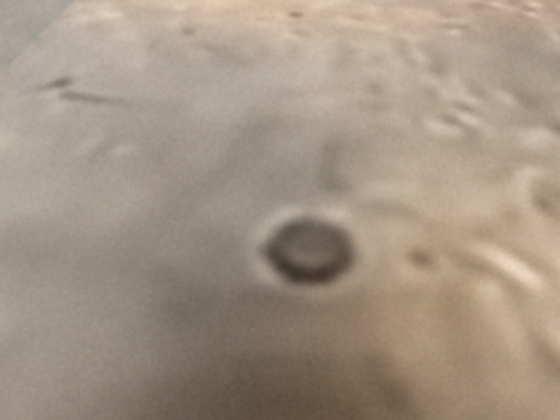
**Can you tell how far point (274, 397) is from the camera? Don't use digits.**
three centimetres

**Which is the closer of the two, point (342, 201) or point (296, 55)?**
point (342, 201)

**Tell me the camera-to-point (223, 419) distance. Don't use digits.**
three centimetres

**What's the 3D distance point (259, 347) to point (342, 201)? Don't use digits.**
two centimetres

